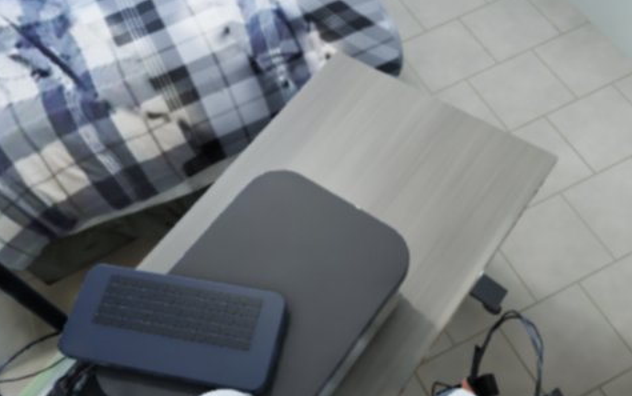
> What is the distance between the camera and the keyboard near (120,327), in feet?
3.6
> How far does the spot at pixel (394,8) lie from the point of view of this shot, in feet?
9.0
> Tell me how far into the scene the spot at pixel (484,246) sits, measured from the camera. Answer in feet.
4.3
> How far does the spot at pixel (615,99) lie from the point of view of this shot, in feet?
7.7
